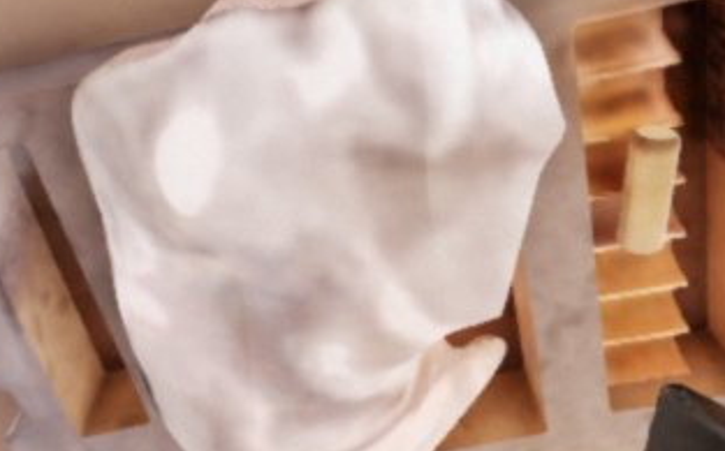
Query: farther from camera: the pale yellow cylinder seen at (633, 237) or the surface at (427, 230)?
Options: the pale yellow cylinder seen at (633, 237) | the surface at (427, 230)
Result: the pale yellow cylinder seen at (633, 237)
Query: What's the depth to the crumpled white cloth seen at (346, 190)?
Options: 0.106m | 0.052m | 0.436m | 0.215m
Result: 0.106m
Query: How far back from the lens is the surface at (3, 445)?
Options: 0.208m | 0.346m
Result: 0.208m
